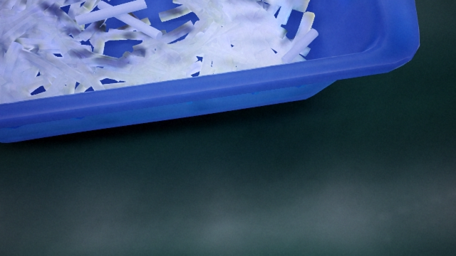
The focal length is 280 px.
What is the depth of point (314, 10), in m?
0.140
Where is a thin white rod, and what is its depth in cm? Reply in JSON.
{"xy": [88, 18], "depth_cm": 13.7}
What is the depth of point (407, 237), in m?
0.134
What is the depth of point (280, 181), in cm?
14.1
